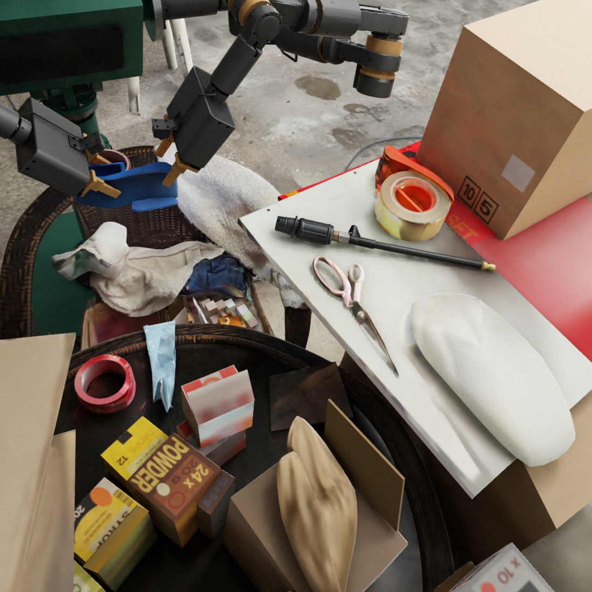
Operator: the depth at the brown packing paper seen at (315,473)? Give it in inches. Digits only.
Robot: 28.2
Operator: what depth is the crumpled white cloth seen at (109,265) at
Give it in inches. Digits only.
Robot: 50.7
Operator: Tell me how far into the scene the white package seen at (473,365) sits, measured from the camera. Give it in inches. Digits only.
Robot: 32.3
Operator: Can you estimate how far the brown packing paper seen at (315,473) is from the crumpled white cloth seen at (109,265)? Give it in inches. Digits only.
Robot: 30.7
Operator: In this picture, how far from the camera is the cardboard box seen at (554,122)? Give it in inches. Digits only.
Robot: 33.7
Operator: depth from camera for the tape roll seen at (401,189)
Give it in inches. Digits only.
Robot: 39.7
Operator: Looking at this photo, what's the depth of the spot at pixel (246,206)? Give it in inches. Digits only.
Robot: 53.8
Operator: Give me the depth of the spot at pixel (121,533). Give it in inches. Digits only.
Robot: 29.5
